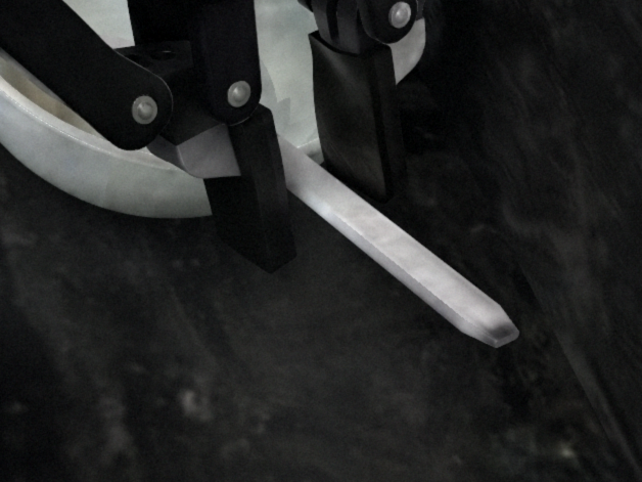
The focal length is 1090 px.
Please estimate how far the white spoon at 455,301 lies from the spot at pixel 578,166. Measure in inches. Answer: Around 4.2 inches.
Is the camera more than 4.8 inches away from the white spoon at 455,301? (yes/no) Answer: Yes.
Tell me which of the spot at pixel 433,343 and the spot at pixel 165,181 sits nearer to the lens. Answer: The spot at pixel 165,181.
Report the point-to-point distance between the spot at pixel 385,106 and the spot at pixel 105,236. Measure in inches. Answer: Around 4.0 inches.
